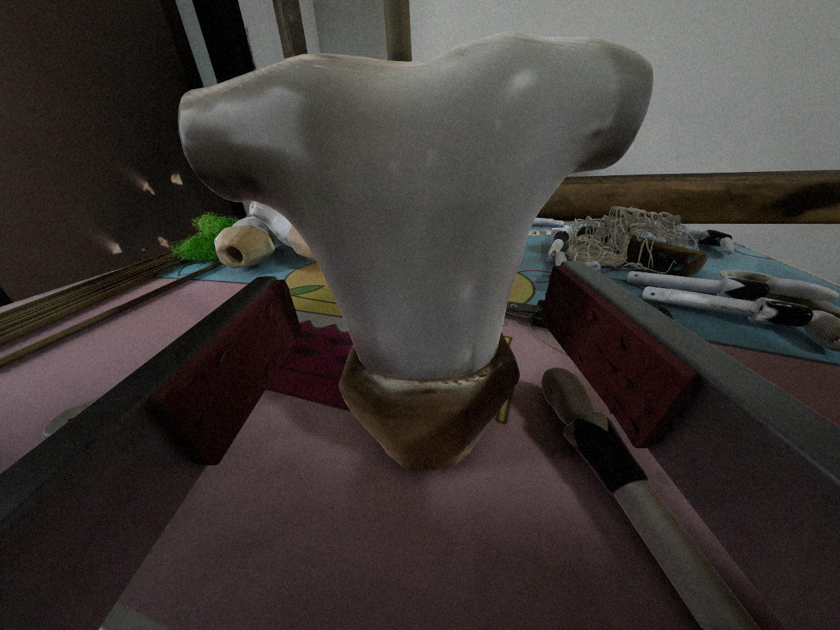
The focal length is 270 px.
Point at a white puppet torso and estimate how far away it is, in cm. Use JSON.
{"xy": [482, 116], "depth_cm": 3.7}
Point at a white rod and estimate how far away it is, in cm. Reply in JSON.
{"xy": [758, 312], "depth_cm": 14.2}
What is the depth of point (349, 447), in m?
0.10
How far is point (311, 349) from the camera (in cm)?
15.0
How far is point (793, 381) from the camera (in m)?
0.11
